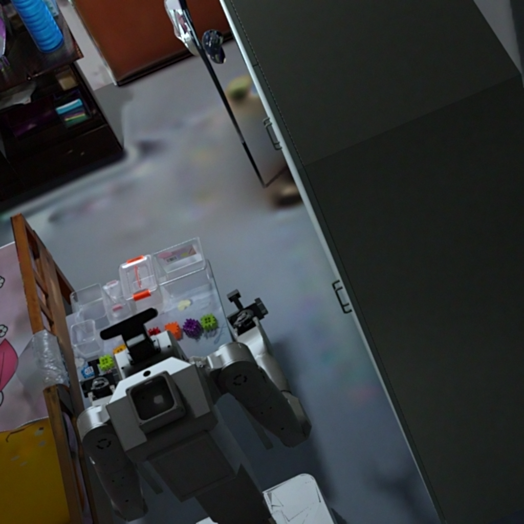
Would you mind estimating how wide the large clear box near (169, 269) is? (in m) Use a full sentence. For the large clear box near (169, 269), the width is 0.20m.
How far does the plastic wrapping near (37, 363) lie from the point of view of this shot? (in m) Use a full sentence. The picture puts the plastic wrapping near (37, 363) at a depth of 4.75m.
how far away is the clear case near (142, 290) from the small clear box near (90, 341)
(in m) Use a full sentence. Between the small clear box near (90, 341) and the clear case near (142, 290), the distance is 0.27m.
